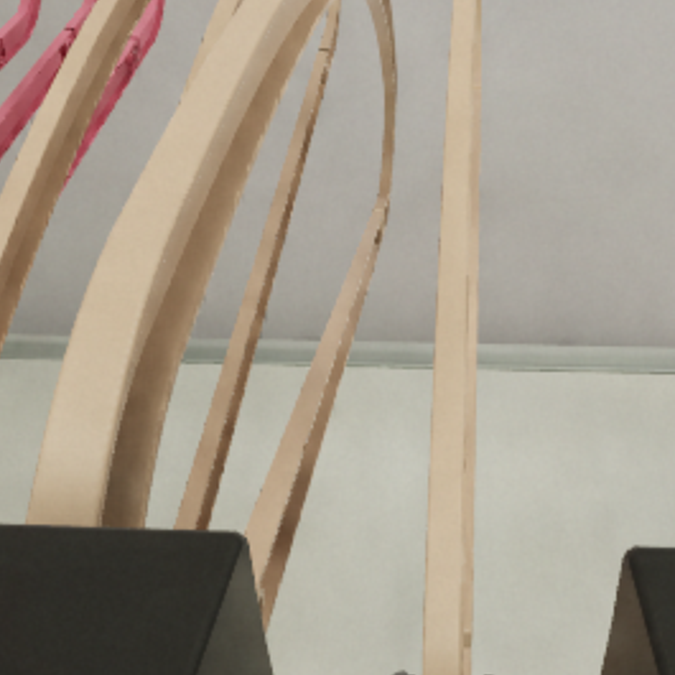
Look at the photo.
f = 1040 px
The spot at pixel (x=210, y=449) has a depth from the camera of 26.0 cm.
Out of the spot at pixel (x=233, y=370) and the spot at pixel (x=368, y=487), the one further from the camera is the spot at pixel (x=368, y=487).
Comparing the spot at pixel (x=505, y=408) and the spot at pixel (x=475, y=184), the smaller distance from the camera belongs to the spot at pixel (x=475, y=184).
The camera is separated from the spot at pixel (x=594, y=475) by 68.5 cm.
The camera depth at the spot at pixel (x=403, y=373) is 76.7 cm.
As the crow flies, the spot at pixel (x=475, y=184) to the spot at pixel (x=210, y=449) is 15.5 cm.
The straight-line distance between the spot at pixel (x=403, y=373) and the spot at pixel (x=233, y=370) is 49.1 cm.
